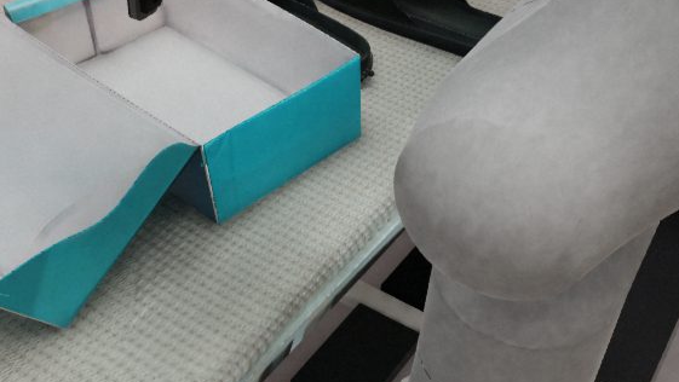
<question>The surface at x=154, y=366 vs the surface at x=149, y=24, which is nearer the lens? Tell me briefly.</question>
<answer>The surface at x=154, y=366, I think.</answer>
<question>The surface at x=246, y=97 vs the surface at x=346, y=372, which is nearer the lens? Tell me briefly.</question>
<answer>The surface at x=246, y=97, I think.</answer>
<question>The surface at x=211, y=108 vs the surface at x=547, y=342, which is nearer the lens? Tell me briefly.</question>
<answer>The surface at x=547, y=342, I think.</answer>
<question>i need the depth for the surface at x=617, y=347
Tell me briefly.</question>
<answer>I'd estimate 115.1 centimetres.</answer>
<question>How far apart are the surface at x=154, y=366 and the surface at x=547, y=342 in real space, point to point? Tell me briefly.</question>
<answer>I get 36.7 centimetres.</answer>
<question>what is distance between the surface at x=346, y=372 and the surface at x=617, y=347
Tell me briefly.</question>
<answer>The distance is about 62.2 centimetres.</answer>
